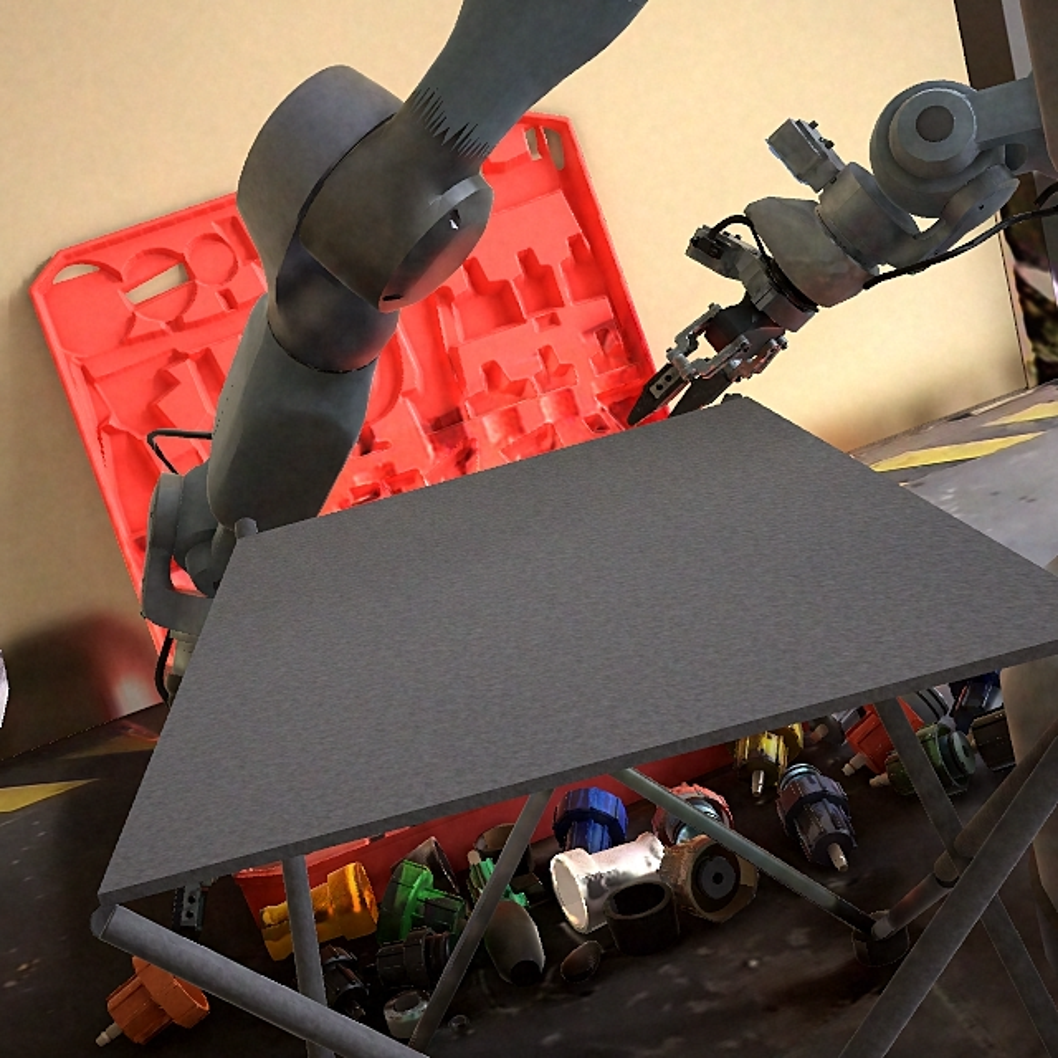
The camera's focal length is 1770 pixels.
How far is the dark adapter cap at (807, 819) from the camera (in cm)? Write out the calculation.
Real size ≈ 4.8 cm
Opposite edges: (782, 825), (849, 811)
Size in the image = √((849 - 782)² + (825 - 811)²) = 68 px
Distance from the camera = focal length × real size / size in the image = 1770 × 4.8 / 68 = 124.9 cm
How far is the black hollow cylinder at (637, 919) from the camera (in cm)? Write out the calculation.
Real size ≈ 4.5 cm
Opposite edges: (610, 928), (675, 907)
Size in the image = √((675 - 610)² + (928 - 907)²) = 68 px
Distance from the camera = focal length × real size / size in the image = 1770 × 4.5 / 68 = 117.1 cm
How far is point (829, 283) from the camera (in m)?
1.285
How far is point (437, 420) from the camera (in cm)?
180.0
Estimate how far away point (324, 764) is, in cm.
62.0
